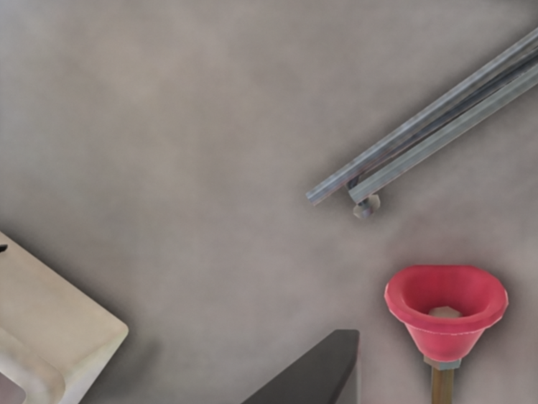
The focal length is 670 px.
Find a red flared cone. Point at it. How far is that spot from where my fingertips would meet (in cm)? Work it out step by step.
Where the fingertips would meet: pixel (453, 362), depth: about 10.7 cm
Red flared cone: pixel (427, 302), depth: about 13.4 cm
Forward = object depth - fingertip depth = 13.4 - 10.7 = 2.7 cm
Right of the fingertips: about -0.2 cm
Down from the fingertips: about -0.4 cm
Distance = sqrt(forward^2 + right^2 + down^2) = sqrt(2.7^2 + (-0.2)^2 + (-0.4)^2) = 2.7 cm
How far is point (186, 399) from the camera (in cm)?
13.7
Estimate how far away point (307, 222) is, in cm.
13.6
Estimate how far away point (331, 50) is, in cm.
13.6
